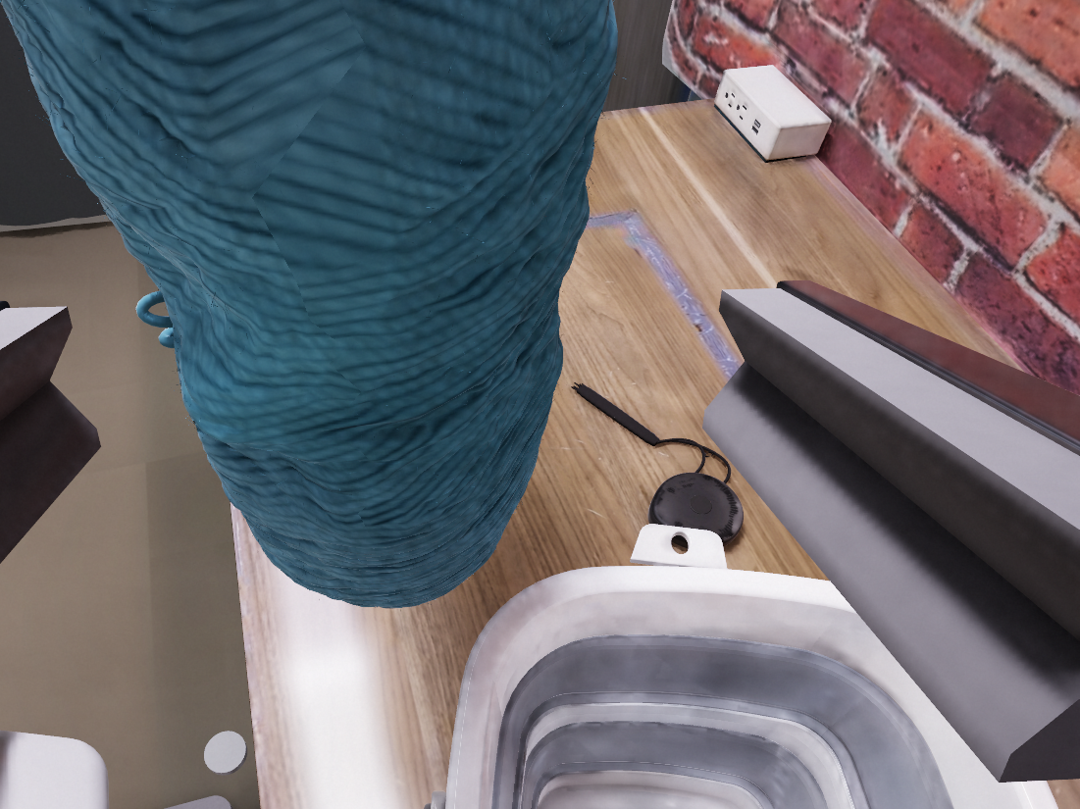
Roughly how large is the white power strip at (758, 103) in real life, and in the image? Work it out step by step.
True size ≈ 15.6 cm
Opposite edges: (724, 71), (812, 154)
Size in pixels = sqrt((812 - 724)^2 + (154 - 71)^2) = 121 px
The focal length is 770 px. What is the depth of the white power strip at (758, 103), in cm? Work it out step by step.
Depth = focal length * true size / size in pixels = 770 * 15.6 / 121 = 99.3 cm
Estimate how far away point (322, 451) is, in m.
0.18
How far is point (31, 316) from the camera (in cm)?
9.2
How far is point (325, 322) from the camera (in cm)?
14.7
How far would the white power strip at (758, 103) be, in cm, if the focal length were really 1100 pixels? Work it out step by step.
Depth = focal length * true size / size in pixels = 1100 * 15.6 / 121 = 141.8 cm
